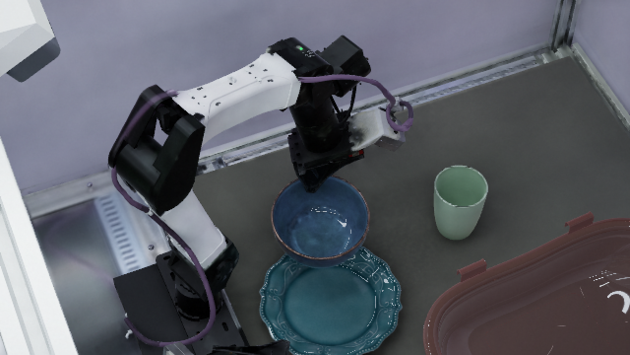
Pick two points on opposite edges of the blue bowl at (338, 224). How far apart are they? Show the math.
Physical size ≈ 14.0 cm
Edges: (272, 227), (370, 217)
Size in pixels = √((370 − 272)² + (227 − 217)²) = 99 px
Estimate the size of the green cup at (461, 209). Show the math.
Physical size ≈ 11.6 cm
Edges: (461, 165), (461, 239)
Size in pixels = 239 − 165 = 74 px
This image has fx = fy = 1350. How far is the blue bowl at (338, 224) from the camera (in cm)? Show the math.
Distance = focal length × physical size / size in pixels = 1350 × 14.0 / 99 = 190.9 cm
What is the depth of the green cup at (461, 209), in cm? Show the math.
Distance = focal length × physical size / size in pixels = 1350 × 11.6 / 74 = 211.6 cm
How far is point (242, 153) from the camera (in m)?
2.174
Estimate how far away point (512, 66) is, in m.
2.290
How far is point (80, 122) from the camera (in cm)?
204.8
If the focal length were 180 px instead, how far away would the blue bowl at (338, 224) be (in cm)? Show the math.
Distance = focal length × physical size / size in pixels = 180 × 14.0 / 99 = 25.5 cm
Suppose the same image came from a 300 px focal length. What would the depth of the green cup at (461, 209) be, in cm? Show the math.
Distance = focal length × physical size / size in pixels = 300 × 11.6 / 74 = 47.0 cm
